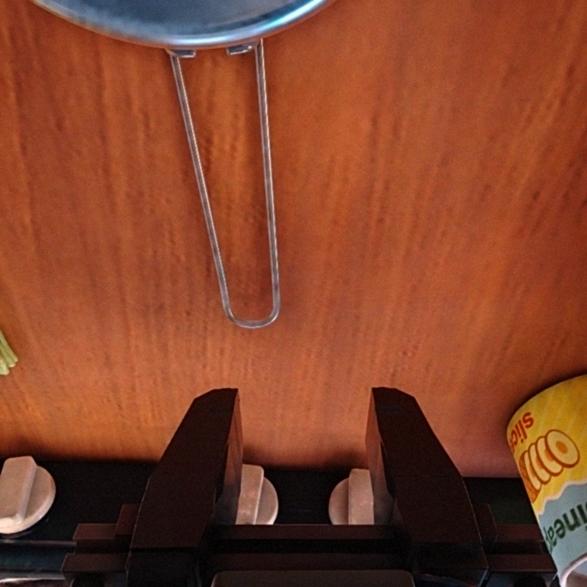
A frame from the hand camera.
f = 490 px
How far away does point (235, 78) sit from the point where this was shot? Measure in centimetres. Reply in plain English. Around 11.0 centimeters.
What distance separates point (398, 143) from the camera? Measure in centimetres. Reply in plain English. 12.0 centimeters or so.
quick q: point (64, 528) farther from cam than point (20, 27)? Yes or no? yes
